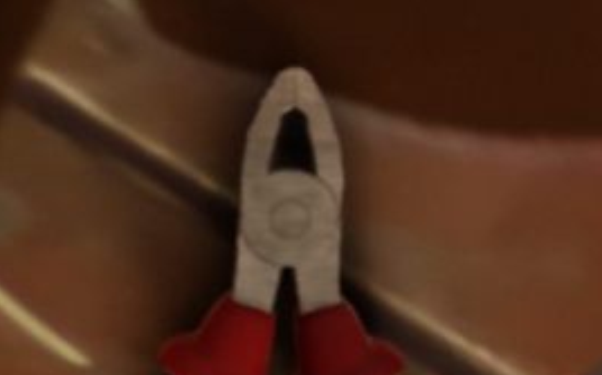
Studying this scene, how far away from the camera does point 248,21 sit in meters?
0.234

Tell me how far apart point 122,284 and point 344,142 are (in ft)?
0.203

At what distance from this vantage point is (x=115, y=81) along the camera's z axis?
0.232 m

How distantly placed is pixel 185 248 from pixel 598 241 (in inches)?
3.99

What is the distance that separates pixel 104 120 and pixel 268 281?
0.054m

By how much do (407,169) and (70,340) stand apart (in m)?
0.089

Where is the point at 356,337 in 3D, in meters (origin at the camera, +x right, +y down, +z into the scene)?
(0.012, 0.033, 0.217)

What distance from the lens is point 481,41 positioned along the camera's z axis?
0.782ft

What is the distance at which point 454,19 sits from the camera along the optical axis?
9.35 inches

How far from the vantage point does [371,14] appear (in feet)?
0.774

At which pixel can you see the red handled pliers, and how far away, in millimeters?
[270,191], 216 millimeters

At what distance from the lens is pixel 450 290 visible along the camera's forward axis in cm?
24.1

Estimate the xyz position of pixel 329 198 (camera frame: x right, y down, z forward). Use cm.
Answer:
(0.6, 0.3, 21.7)

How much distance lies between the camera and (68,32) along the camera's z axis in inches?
9.10

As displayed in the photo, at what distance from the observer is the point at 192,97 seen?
0.767ft
